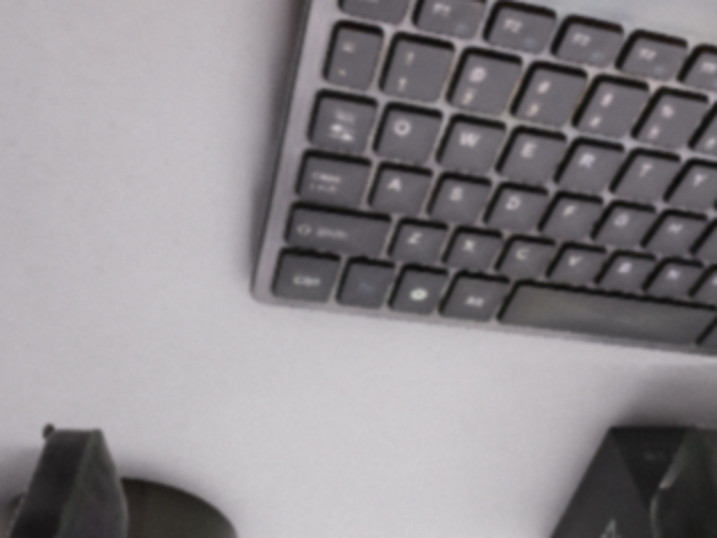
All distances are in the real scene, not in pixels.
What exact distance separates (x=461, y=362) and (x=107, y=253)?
13.9cm

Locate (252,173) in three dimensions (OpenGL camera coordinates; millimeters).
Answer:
(-32, 29, -225)

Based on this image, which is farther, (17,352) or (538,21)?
(17,352)

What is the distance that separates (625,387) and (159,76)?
0.221 meters

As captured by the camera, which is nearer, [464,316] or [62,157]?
[62,157]

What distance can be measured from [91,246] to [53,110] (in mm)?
47

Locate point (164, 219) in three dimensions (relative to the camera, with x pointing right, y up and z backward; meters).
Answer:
(-0.062, 0.016, -0.231)

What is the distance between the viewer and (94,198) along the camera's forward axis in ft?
0.735

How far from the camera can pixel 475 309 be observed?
0.830ft

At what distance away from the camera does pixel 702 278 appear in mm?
254

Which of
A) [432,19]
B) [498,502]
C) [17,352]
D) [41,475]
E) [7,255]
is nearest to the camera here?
[41,475]

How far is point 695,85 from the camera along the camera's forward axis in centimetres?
19.8

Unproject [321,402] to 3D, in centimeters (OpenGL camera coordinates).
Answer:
(-1.5, -5.5, -29.1)

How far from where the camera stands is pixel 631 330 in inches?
10.53

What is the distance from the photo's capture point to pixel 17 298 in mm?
244

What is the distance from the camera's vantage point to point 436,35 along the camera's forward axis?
18.6 cm

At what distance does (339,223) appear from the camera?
0.221 m

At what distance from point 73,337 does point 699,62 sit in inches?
8.45

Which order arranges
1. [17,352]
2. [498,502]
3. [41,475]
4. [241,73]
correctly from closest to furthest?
[41,475] → [241,73] → [17,352] → [498,502]

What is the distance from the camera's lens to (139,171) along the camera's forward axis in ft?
0.723

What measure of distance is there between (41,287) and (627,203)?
19.2cm
